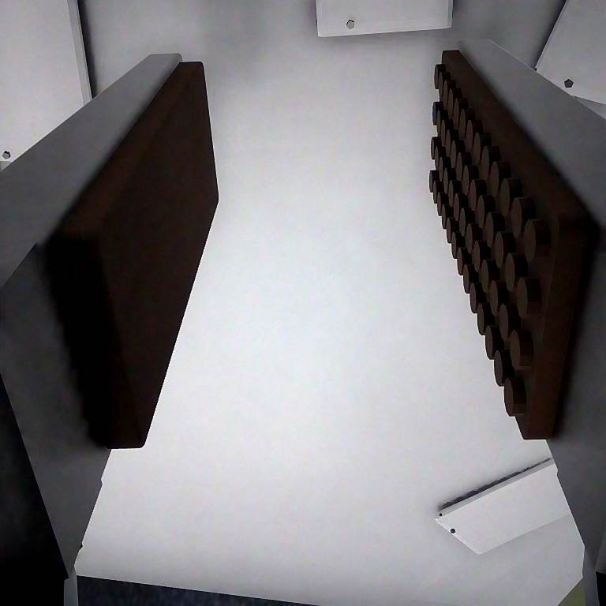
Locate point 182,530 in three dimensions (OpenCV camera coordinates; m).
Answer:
(-0.036, 0.068, 0.212)

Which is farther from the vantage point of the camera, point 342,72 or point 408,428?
point 408,428

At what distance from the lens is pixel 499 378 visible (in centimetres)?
6.2

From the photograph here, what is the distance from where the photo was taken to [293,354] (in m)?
0.17

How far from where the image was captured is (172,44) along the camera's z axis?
0.399 feet

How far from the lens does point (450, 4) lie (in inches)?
4.40

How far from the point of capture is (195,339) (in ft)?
0.54

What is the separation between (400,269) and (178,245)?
0.270 ft

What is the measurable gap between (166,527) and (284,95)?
13.9cm

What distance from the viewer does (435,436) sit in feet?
0.60

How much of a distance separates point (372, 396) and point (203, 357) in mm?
43

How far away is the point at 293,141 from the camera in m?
0.13

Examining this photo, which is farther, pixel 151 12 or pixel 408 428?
pixel 408 428

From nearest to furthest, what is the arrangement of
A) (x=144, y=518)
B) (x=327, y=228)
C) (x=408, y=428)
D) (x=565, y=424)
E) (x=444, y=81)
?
(x=565, y=424), (x=444, y=81), (x=327, y=228), (x=408, y=428), (x=144, y=518)

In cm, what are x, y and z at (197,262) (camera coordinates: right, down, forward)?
(-1.3, -0.5, 8.5)

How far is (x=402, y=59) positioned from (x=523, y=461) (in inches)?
4.51

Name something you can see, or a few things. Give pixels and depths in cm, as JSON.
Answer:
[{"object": "loose white strap", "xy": [529, 495], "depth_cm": 19.0}]

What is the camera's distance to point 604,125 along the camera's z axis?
2.39 inches
